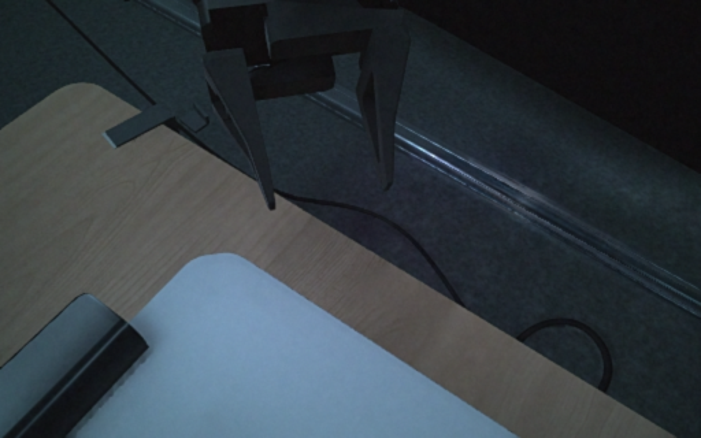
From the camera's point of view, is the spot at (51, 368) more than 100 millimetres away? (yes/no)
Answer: Yes.
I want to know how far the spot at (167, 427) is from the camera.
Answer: Somewhere near 224 millimetres.
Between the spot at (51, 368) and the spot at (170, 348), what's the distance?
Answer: My estimate is 43 millimetres.
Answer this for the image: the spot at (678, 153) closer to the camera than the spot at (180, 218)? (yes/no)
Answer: No.
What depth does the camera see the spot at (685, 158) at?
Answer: 1103 millimetres, roughly.
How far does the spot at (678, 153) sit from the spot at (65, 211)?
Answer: They're about 1052 millimetres apart.
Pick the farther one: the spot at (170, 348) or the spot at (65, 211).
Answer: The spot at (65, 211) is farther.
